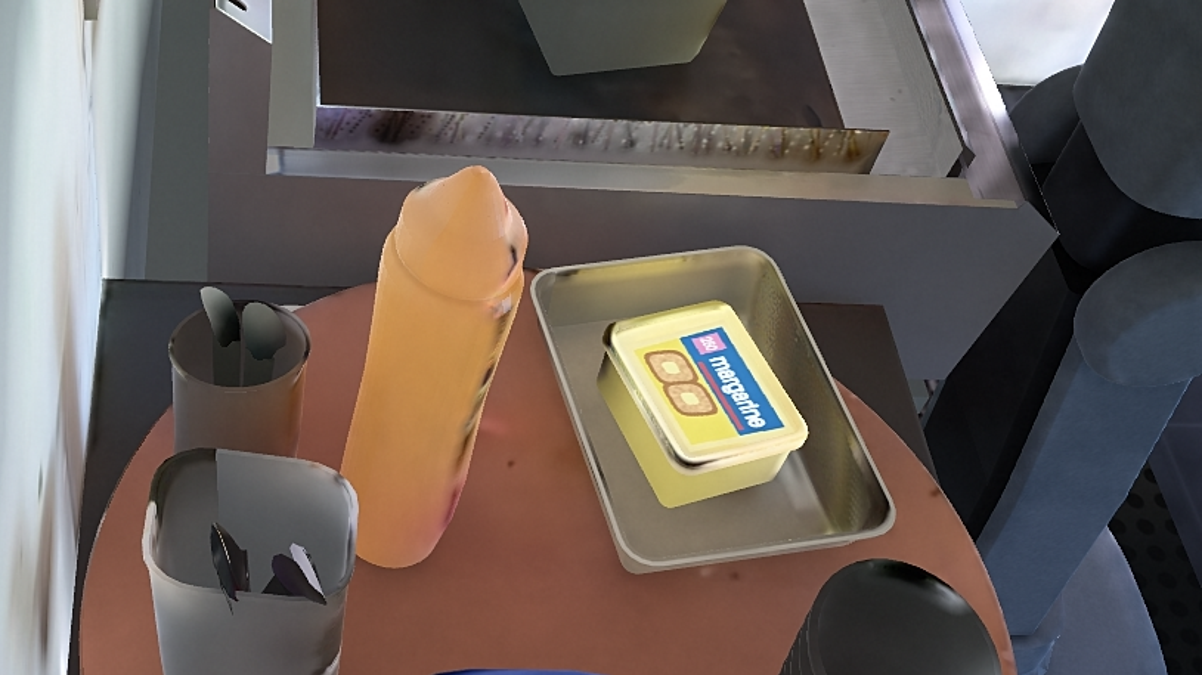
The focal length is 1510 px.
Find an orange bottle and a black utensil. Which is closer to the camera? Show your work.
Orange bottle: at (428, 355), depth ≈ 80.9 cm
Black utensil: at (229, 569), depth ≈ 72.9 cm
Depths: 72.9 < 80.9
Answer: black utensil
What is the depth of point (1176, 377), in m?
1.262
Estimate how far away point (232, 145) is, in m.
1.034
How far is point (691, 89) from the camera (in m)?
1.190
